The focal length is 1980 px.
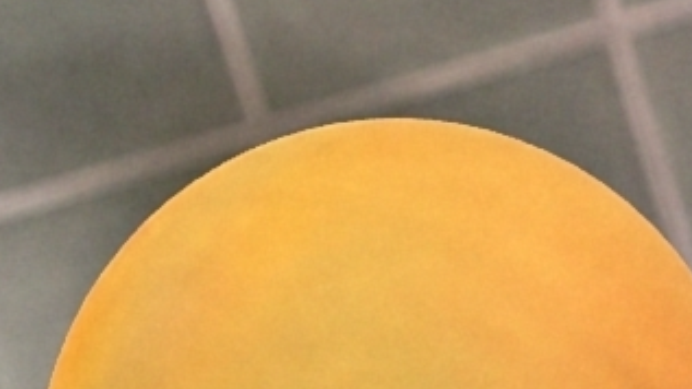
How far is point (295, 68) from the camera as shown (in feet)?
0.654

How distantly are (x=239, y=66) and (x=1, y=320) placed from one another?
3.7 centimetres

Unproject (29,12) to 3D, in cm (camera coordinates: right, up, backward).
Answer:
(-3.2, 1.8, -19.8)

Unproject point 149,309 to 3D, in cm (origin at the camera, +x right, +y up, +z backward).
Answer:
(-1.5, -0.9, -15.6)

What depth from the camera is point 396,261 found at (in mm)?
150

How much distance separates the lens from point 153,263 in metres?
0.160

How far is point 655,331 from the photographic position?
0.155 m

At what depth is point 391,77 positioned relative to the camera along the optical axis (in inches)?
7.84

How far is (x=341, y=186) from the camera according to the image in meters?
0.157

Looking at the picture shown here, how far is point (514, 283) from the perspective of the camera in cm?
15.0

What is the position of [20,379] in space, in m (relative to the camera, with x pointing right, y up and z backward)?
(-0.034, -0.019, -0.209)

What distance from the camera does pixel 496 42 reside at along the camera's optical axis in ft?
0.649

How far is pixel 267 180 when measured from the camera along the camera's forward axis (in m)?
0.161
